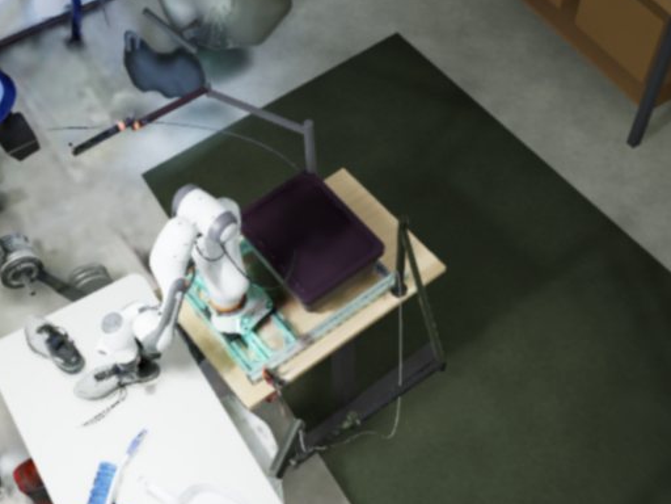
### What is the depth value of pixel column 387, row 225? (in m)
3.67

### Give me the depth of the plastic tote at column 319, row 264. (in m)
3.37

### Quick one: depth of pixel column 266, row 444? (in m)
3.30

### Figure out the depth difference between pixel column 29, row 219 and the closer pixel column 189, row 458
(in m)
1.64

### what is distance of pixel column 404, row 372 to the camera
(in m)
4.03

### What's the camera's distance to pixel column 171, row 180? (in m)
4.76

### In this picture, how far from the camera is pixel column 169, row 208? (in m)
4.67

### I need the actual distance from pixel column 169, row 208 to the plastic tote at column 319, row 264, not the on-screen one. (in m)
1.52

